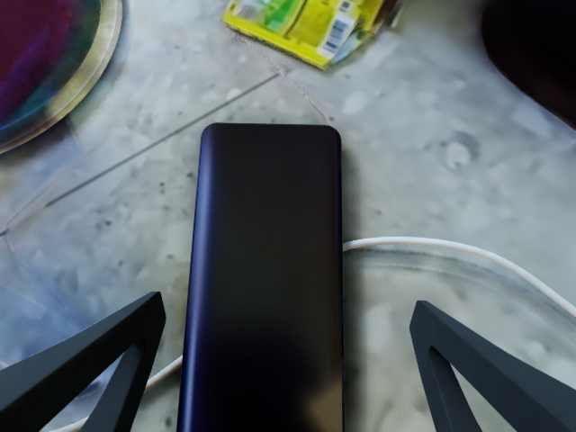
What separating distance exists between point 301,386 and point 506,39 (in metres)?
0.183

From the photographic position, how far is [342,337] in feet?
0.397

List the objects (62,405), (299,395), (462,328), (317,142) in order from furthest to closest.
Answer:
(317,142) → (299,395) → (462,328) → (62,405)

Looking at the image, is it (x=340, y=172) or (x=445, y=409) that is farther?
(x=340, y=172)

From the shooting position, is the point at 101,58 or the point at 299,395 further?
the point at 101,58

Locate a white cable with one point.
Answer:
[354, 245]

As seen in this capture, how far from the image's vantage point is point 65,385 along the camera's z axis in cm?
6.3

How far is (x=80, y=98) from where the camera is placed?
0.146 m

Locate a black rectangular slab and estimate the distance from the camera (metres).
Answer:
(252,262), 0.126 metres

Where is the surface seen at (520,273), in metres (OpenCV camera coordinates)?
(0.097, 0.024, 0.126)

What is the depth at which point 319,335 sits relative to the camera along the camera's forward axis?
0.121 metres

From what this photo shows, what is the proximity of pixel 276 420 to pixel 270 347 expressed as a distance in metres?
0.026

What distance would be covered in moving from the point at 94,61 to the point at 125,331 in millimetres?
135

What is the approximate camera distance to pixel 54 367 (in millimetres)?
61

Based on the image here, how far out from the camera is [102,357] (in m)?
0.074

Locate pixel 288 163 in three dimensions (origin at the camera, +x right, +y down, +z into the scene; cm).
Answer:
(0.0, -2.3, 13.5)

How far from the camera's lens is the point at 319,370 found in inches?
4.65

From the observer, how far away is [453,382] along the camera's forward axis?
0.090m

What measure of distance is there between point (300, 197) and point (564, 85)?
13.3 centimetres
